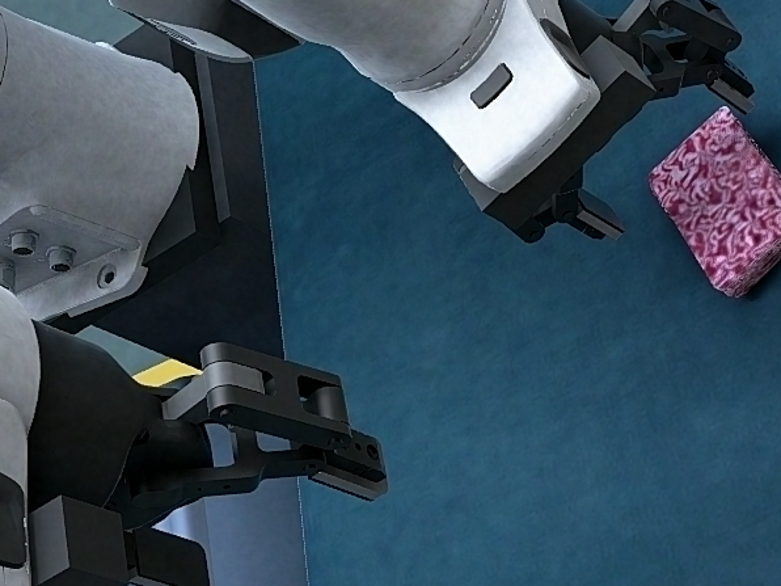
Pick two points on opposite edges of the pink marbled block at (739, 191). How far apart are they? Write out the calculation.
Real size ≈ 5.8 cm
Endpoints: (682, 234), (771, 168)
Size in the image = √((771 − 682)² + (234 − 168)²) = 111 px
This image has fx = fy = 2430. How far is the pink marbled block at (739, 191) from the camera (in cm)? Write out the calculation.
Depth = focal length × real size / size in the image = 2430 × 5.8 / 111 = 127.0 cm
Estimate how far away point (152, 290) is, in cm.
153.2
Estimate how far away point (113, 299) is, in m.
1.49
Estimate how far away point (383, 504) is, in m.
1.33
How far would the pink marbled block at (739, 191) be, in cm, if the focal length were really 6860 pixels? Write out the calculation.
Depth = focal length × real size / size in the image = 6860 × 5.8 / 111 = 358.5 cm
